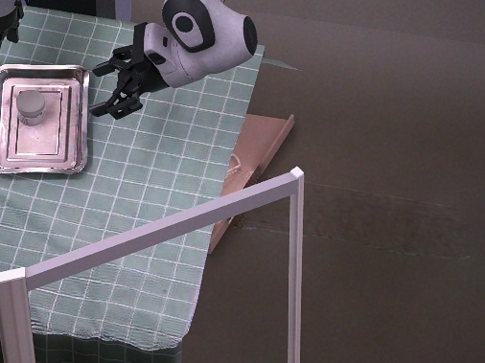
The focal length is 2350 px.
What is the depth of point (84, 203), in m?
4.263
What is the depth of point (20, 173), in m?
4.302
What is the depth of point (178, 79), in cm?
417.8
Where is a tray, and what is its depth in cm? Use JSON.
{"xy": [65, 84], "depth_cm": 442.5}
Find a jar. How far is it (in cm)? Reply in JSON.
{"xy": [24, 119], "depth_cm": 434.9}
